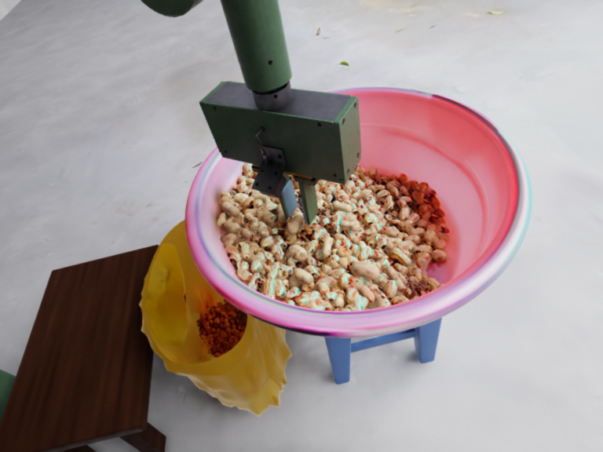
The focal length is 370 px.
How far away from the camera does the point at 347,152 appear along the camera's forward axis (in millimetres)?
337

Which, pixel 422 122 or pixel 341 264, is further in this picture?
pixel 422 122

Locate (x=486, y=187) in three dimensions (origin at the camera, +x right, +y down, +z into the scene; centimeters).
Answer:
(23.0, -4.8, 45.5)

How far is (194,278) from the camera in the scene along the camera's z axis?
2.511ft

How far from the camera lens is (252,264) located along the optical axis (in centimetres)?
41.8

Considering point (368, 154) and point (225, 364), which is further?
point (368, 154)

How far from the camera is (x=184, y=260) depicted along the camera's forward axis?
0.73m

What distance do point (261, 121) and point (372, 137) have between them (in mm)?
297

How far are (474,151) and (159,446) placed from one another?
71.8 cm

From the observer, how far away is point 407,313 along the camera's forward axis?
31.6 cm

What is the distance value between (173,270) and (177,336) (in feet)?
0.42

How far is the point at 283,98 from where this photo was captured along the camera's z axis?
0.33 metres

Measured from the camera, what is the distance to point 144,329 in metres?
0.54

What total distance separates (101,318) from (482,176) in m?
0.65

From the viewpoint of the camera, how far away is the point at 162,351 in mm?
521

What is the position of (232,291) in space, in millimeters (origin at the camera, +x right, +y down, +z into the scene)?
(-69, 65, 362)

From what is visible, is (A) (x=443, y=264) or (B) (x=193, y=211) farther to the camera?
(A) (x=443, y=264)

